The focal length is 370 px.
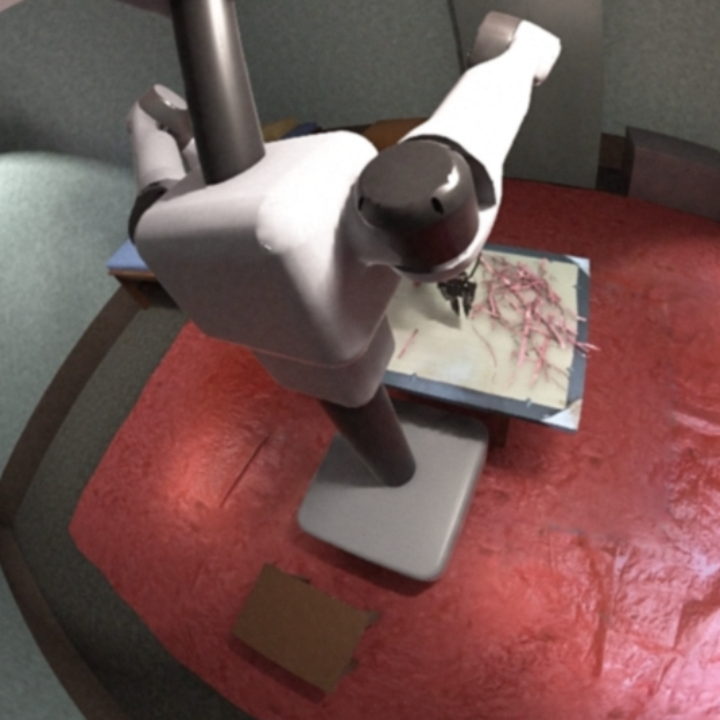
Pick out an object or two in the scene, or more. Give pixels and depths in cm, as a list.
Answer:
- low stool [309,618]: 84.5 cm

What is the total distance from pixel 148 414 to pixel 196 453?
1.703ft

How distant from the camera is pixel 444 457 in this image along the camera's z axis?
3.406 ft

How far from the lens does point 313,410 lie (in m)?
1.586

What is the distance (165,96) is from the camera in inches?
20.99

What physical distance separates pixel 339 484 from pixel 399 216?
960 millimetres

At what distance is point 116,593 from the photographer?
4.114 feet

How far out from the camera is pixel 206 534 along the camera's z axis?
1.348 m

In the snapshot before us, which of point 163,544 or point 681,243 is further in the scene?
point 681,243

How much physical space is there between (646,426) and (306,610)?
4.505ft

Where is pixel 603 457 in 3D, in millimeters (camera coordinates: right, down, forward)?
(894, 359, 1112)

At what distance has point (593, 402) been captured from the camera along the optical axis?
1245 millimetres

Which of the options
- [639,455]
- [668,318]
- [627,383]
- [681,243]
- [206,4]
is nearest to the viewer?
[206,4]

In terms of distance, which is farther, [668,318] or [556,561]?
[668,318]

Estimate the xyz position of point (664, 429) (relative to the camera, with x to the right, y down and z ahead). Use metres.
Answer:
(1.192, 0.269, 1.076)

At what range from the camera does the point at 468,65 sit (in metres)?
0.387

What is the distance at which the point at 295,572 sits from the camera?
46.51 inches

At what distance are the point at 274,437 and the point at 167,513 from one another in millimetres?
657
